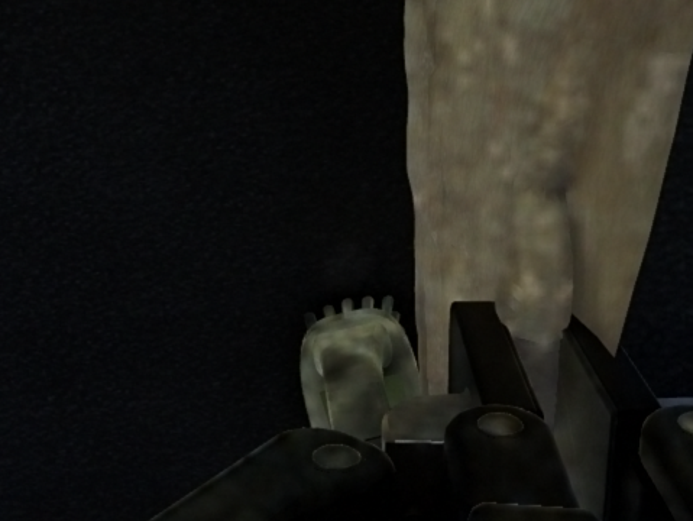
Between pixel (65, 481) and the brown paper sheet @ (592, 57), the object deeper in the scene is pixel (65, 481).
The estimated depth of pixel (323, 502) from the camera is 4.4 inches.
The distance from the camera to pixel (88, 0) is 14.3 inches.
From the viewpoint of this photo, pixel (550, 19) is 6.6 inches away.
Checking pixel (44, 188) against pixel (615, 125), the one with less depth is pixel (615, 125).
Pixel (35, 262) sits 15.4 inches from the camera.
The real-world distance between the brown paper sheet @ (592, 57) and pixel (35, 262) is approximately 10.9 inches.
